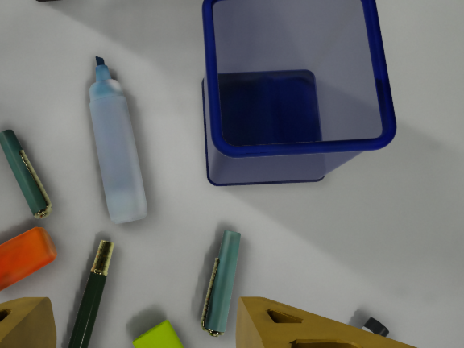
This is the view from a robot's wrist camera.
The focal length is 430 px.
- the light blue highlighter seen at (109, 138) longest visible dimension: 11.5 centimeters
- Euclidean the dark green fountain pen seen at (101, 263)–the light blue highlighter seen at (109, 138): 7.9 centimeters
- breadth of the light blue highlighter seen at (109, 138): 2.5 centimeters
- distance camera to the teal fountain pen cap seen at (229, 264): 26.3 centimeters
